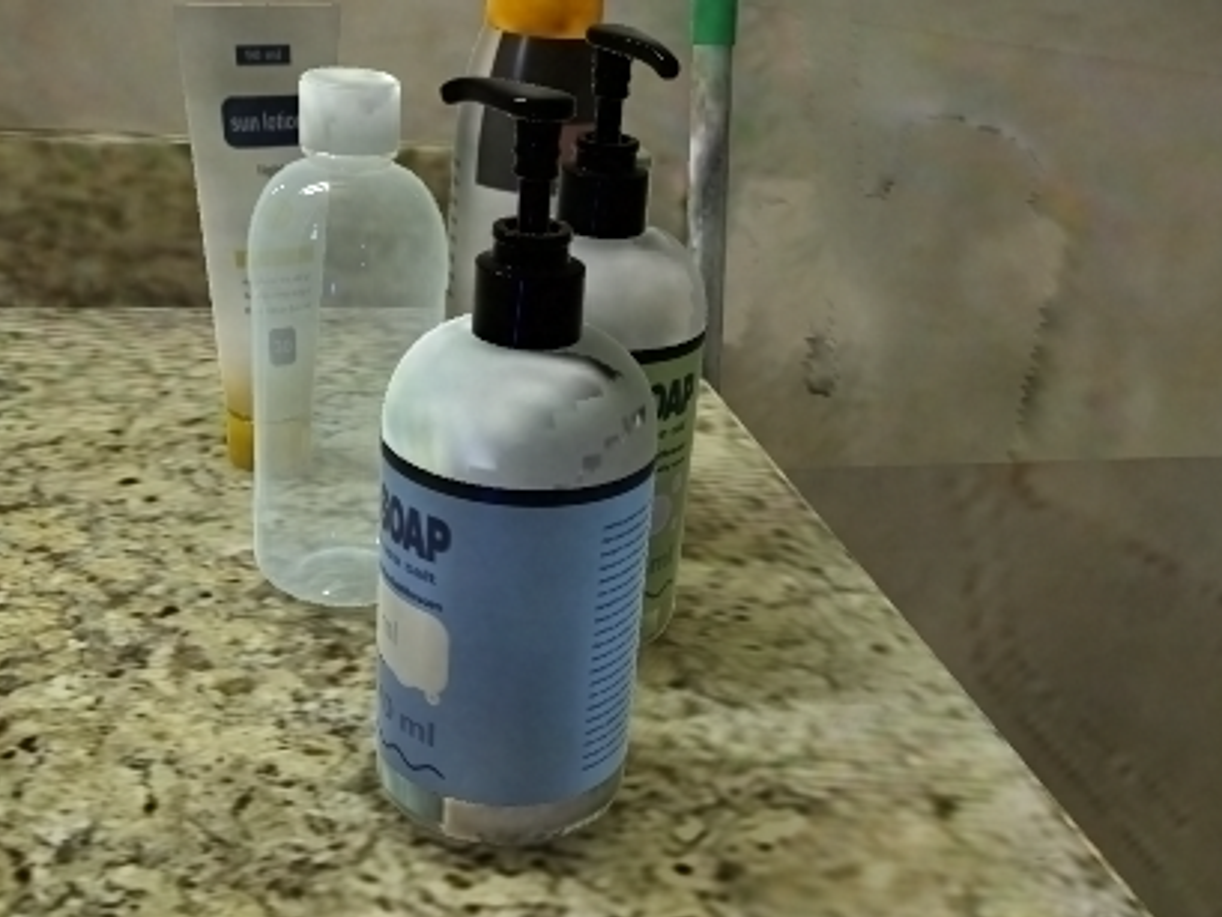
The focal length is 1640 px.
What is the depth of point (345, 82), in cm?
46.2
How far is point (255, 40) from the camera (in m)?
0.551
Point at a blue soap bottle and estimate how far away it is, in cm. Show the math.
Pixel: (527, 569)
Opposite edges: (379, 571), (641, 591)
Span in the image = √((641 − 379)² + (591 − 571)²) = 263 px
Real span ≈ 6.4 cm
Distance from the camera = focal length × real span ÷ span in the image = 1640 × 6.4 ÷ 263 = 39.9 cm
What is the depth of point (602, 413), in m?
0.373
